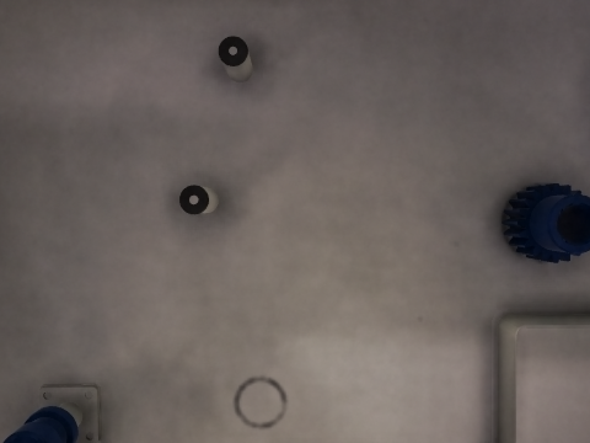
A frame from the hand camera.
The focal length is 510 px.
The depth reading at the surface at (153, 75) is 5.9 inches.
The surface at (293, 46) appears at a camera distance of 5.9 inches.
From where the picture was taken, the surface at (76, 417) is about 5.8 inches away.
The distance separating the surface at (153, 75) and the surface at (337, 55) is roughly 2.2 inches.
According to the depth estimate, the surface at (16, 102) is 5.9 inches from the camera.
